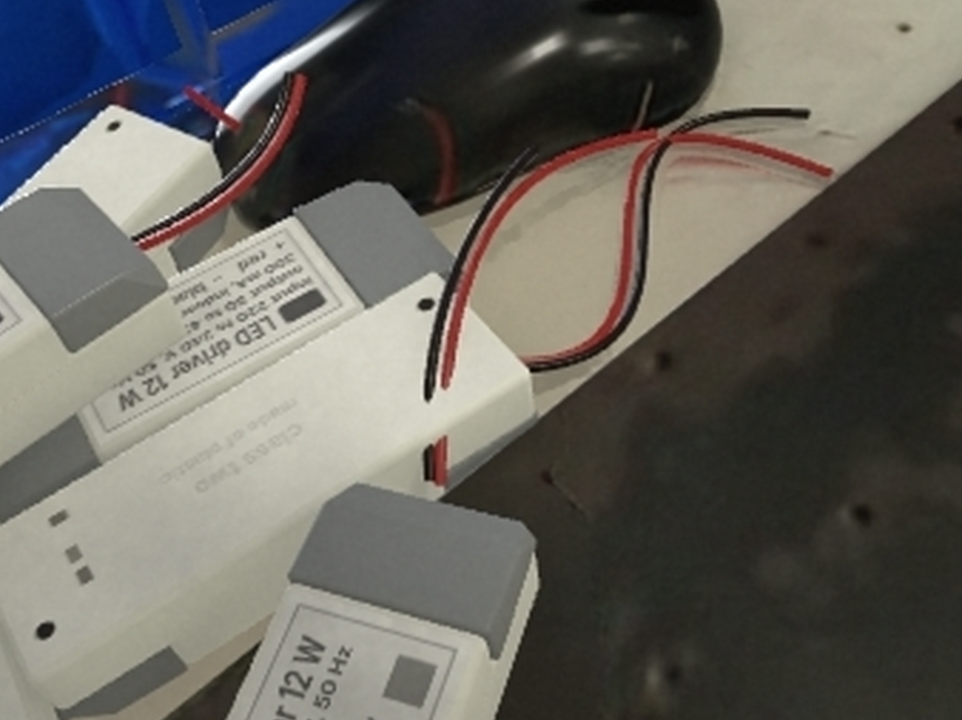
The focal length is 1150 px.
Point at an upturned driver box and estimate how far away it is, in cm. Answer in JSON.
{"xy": [160, 593], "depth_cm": 17.4}
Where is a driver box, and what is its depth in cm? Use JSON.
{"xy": [271, 274], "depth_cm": 20.8}
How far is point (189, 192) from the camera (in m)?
0.233
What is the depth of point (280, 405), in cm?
19.1
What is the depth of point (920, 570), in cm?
17.0
